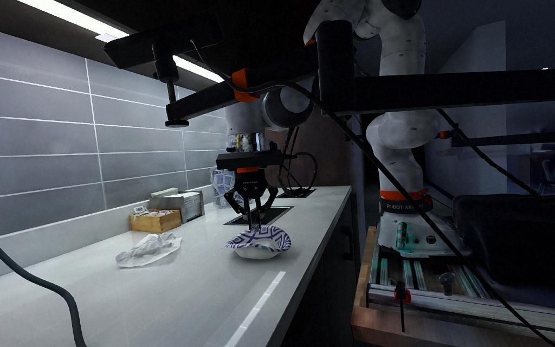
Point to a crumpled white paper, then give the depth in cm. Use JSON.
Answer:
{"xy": [152, 251], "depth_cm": 62.4}

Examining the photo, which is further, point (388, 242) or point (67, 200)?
point (67, 200)

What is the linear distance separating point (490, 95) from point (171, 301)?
532 mm

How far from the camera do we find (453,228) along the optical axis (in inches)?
23.49

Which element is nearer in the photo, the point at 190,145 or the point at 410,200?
the point at 410,200

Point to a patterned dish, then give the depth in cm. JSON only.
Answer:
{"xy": [278, 242], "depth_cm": 59.5}

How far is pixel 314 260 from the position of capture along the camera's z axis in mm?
540

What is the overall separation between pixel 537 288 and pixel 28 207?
48.45 inches

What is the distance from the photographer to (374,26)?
0.614m

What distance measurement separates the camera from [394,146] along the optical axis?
2.050 feet

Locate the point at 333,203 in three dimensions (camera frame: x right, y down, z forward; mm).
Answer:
(252, 134, 1056)

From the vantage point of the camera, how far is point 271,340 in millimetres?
310

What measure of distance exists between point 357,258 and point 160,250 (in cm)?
132.1

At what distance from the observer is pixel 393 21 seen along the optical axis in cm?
58.6

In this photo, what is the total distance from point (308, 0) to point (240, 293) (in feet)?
5.592

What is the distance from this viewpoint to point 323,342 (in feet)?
2.069

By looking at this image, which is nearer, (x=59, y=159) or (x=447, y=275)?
(x=447, y=275)

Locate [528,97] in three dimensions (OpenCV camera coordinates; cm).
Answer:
(25.4, -7.6, 23.4)

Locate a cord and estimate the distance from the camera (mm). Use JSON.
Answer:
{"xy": [68, 296], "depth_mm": 349}

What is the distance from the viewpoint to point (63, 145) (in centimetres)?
73.2
